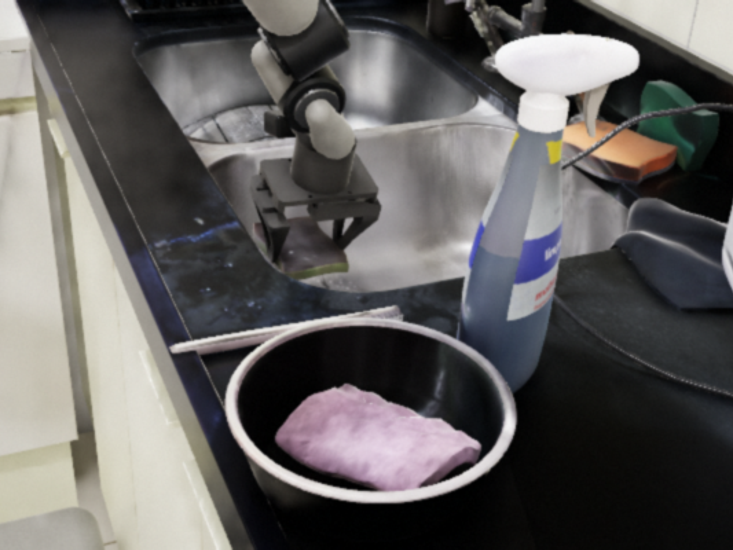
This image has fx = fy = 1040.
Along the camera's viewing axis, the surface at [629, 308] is eighty-seven centimetres out.
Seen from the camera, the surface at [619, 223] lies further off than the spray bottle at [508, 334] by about thirty-seven centimetres.
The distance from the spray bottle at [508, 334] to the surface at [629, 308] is nineteen centimetres.
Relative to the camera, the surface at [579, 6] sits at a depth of one hundred twenty-seven centimetres.
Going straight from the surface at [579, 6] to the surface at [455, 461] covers eighty-one centimetres.
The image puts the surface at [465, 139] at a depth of one hundred twenty-five centimetres.
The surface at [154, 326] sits eighty-one centimetres from the camera.
